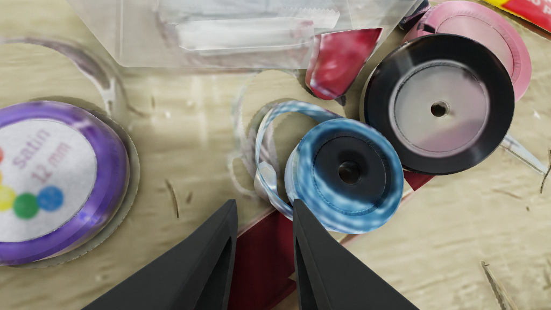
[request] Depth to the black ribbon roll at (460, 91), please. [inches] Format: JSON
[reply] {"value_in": 4.6}
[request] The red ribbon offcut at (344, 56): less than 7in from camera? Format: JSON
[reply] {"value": true}
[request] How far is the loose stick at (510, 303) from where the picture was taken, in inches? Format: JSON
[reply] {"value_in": 4.7}
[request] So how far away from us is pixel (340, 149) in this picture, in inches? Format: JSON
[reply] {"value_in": 4.3}
